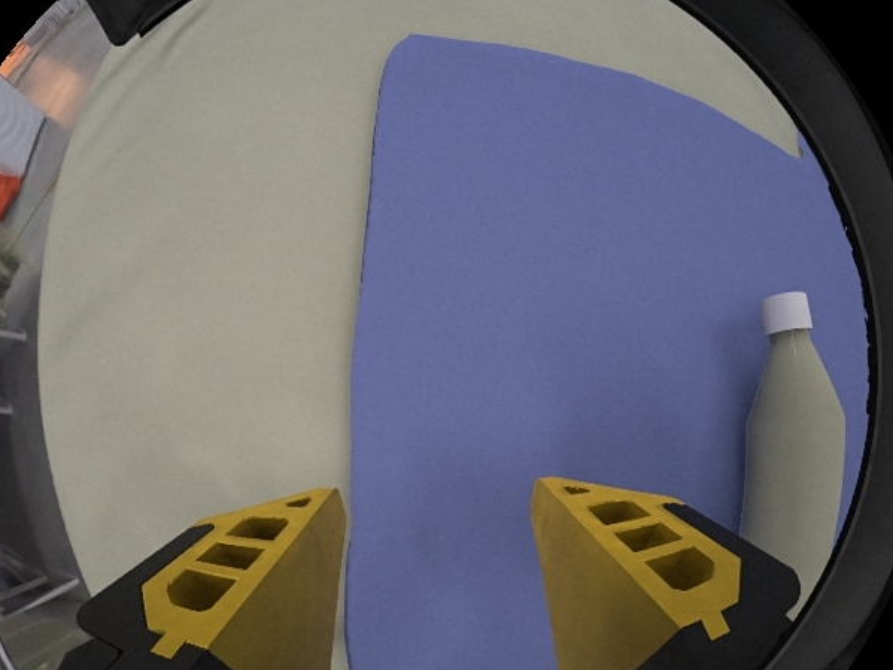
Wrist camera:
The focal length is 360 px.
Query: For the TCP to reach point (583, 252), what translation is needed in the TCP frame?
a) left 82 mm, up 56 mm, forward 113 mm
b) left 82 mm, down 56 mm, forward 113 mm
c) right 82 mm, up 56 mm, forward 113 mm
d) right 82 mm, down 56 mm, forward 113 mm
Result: c)
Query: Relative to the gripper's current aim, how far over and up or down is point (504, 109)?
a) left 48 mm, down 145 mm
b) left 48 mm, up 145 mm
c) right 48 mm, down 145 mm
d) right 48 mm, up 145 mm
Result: d)
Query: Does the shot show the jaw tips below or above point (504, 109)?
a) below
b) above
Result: a)
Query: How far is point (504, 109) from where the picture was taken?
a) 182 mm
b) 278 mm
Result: a)
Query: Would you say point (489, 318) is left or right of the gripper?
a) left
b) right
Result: b)
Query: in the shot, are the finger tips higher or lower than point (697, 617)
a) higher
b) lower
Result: a)
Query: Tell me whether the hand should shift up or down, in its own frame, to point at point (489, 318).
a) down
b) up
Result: b)
